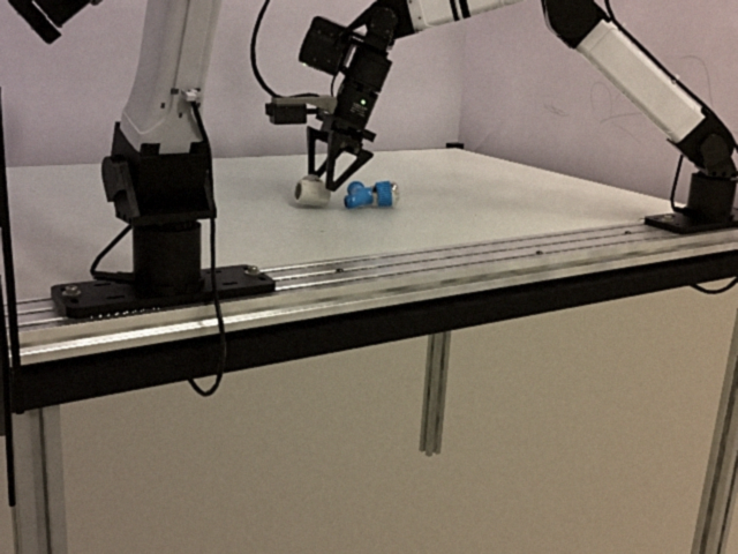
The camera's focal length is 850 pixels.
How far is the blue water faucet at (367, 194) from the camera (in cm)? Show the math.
Real size ≈ 7.9 cm
Opposite edges: (345, 195), (398, 193)
Apparent size = √((398 − 345)² + (195 − 193)²) = 53 px
Distance = focal length × real size ÷ apparent size = 850 × 7.9 ÷ 53 = 126.7 cm
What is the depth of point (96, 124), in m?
1.499
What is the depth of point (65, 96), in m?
1.457
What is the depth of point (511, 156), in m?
1.817
